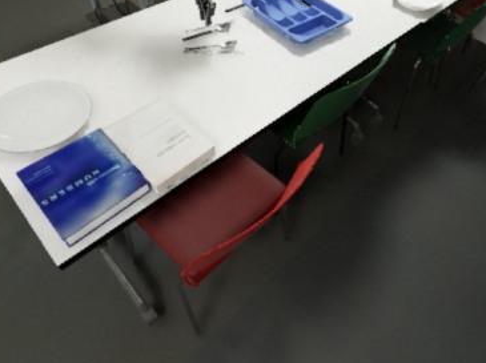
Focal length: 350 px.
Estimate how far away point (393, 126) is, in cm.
207.7
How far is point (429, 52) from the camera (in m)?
1.78
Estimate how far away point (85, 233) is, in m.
0.77
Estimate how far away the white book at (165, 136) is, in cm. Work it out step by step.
Physical span: about 18.4 cm
Opposite edges: (133, 163), (186, 119)
Apparent span = sqrt((186 - 133)^2 + (163 - 119)^2) = 69 px
Distance from the camera = focal length * physical span / apparent span = 350 * 18.4 / 69 = 93.3 cm
